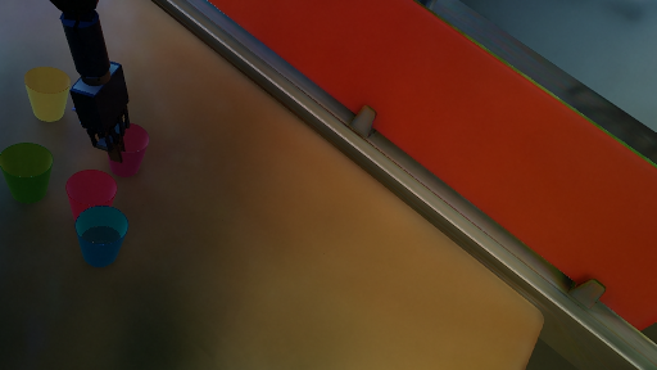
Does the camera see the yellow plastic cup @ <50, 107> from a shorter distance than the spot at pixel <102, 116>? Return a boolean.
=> False
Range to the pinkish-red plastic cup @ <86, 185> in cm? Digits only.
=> 89.5
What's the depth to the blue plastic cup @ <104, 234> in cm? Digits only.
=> 85.8
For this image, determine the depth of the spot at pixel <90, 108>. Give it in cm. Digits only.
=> 78.7
